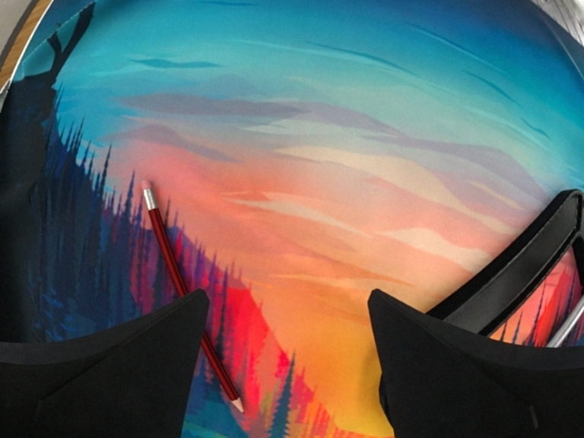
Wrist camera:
How far away from the viewer does the red pencil at (175, 274) sit (centimetres)? Just the number.

16.3

What's the z-distance of point (177, 296) from the camera (centimetres)? Just the number.

16.9

What's the depth to point (19, 186) (centimetres)? Just the number.

16.7

